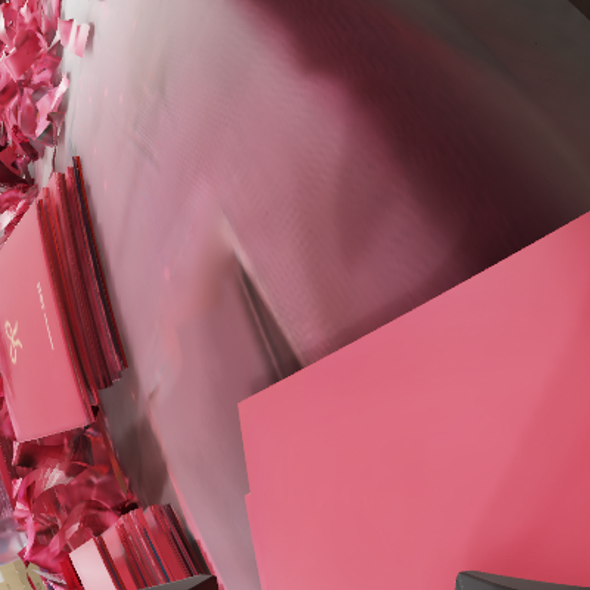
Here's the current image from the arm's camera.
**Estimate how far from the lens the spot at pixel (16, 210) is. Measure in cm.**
45.2 cm

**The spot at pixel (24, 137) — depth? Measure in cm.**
41.5 cm

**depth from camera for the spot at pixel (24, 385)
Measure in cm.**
30.0 cm

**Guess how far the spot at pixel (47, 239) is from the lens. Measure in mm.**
260 mm

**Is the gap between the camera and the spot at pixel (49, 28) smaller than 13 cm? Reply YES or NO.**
NO

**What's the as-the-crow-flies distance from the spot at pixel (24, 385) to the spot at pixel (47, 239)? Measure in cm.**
11.5 cm

